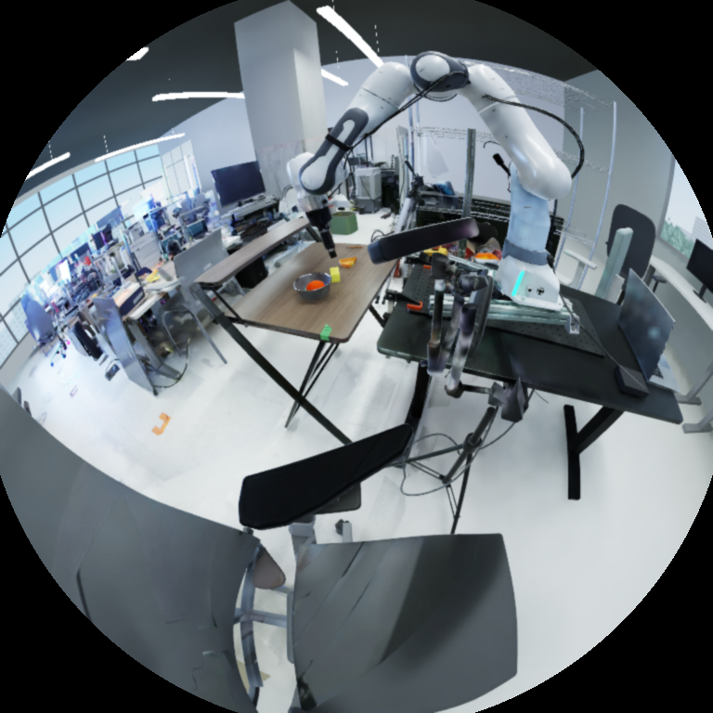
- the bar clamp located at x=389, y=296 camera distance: 68.0 centimeters.
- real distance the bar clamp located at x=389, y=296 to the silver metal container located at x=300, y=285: 29.7 centimeters.
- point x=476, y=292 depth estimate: 58.3 centimeters.
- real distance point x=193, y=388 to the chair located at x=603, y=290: 235.7 centimeters.
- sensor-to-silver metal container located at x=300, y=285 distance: 79.1 centimeters.
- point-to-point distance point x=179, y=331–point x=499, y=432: 258.6 centimeters.
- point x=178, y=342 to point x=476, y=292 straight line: 227.2 centimeters.
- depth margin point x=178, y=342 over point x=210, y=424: 60.9 centimeters.
